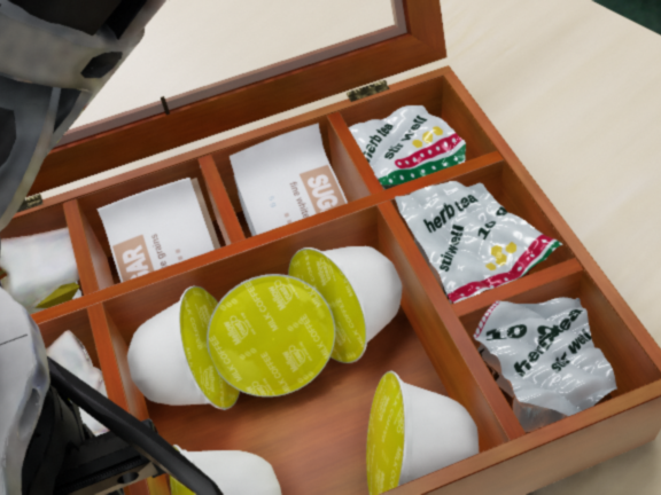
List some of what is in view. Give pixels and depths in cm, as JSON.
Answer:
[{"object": "white tilted capsule", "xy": [373, 280], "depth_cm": 33.7}]

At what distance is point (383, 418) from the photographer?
30.4 centimetres

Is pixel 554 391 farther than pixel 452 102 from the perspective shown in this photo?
No

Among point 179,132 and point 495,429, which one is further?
point 179,132

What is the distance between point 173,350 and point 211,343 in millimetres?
16

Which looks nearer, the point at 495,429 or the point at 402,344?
the point at 495,429

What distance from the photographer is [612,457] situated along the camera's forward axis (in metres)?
0.324

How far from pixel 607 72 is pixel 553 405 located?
0.239 m

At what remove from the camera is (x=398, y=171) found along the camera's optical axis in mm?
360

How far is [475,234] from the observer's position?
347 mm

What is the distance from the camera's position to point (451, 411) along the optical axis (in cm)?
30.1

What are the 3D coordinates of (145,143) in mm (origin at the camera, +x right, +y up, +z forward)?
(-87, 49, 374)

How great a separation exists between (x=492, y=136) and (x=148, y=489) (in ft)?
0.698

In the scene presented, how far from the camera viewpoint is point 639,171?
1.357ft

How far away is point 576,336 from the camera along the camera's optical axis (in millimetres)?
321

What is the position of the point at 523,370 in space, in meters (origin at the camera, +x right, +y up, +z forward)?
(0.074, -0.047, 0.309)

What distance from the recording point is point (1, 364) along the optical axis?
0.183 meters

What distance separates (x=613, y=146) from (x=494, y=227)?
122 mm
